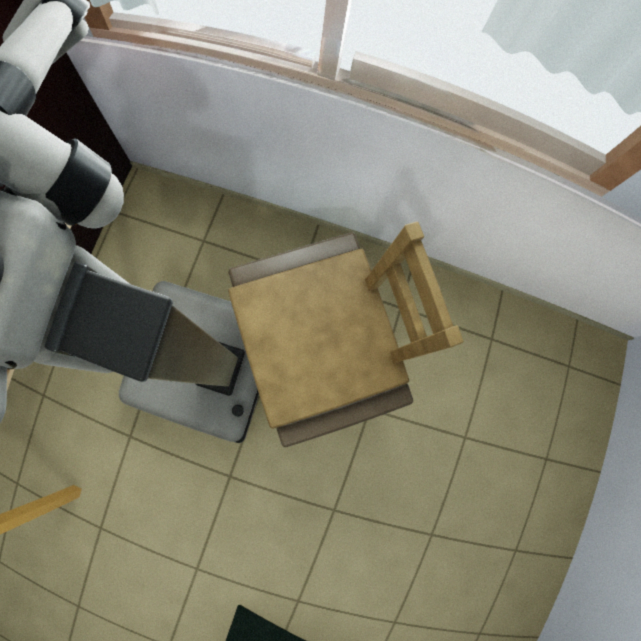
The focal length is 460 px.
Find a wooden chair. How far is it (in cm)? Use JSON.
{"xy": [356, 367], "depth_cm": 119.9}
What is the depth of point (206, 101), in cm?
125.0
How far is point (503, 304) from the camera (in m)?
1.807
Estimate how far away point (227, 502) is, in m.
1.606
